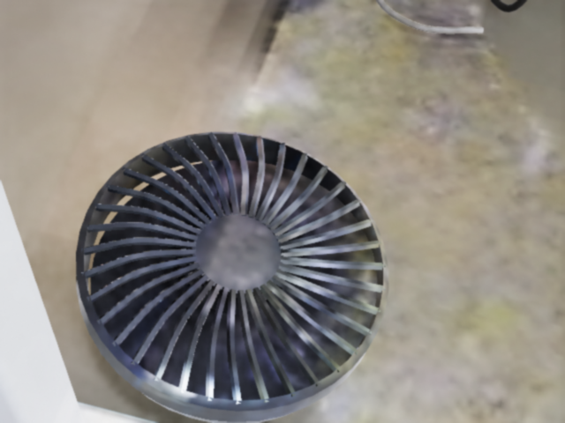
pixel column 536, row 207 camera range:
0.80 meters
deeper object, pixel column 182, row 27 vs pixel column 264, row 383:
pixel column 182, row 27
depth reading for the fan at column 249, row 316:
0.68 meters
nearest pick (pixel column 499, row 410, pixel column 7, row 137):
pixel column 499, row 410
